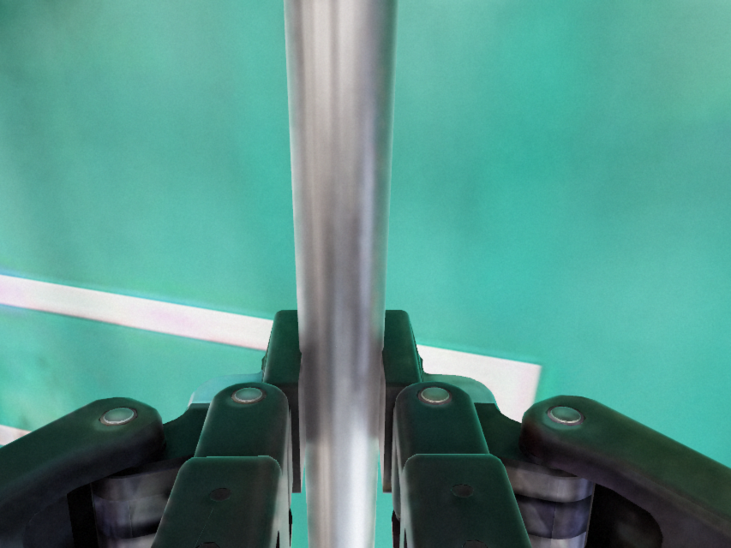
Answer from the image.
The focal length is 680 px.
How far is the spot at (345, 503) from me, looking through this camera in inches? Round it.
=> Around 6in.
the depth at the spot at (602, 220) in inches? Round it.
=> Around 7in.
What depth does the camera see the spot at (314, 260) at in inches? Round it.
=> Around 4in.
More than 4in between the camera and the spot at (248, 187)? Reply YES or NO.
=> YES.
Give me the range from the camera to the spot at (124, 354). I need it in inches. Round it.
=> Around 10in.
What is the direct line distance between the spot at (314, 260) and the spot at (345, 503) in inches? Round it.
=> Around 2in.
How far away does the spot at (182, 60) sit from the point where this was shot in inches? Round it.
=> Around 7in.
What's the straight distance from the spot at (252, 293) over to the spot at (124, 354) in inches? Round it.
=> Around 3in.
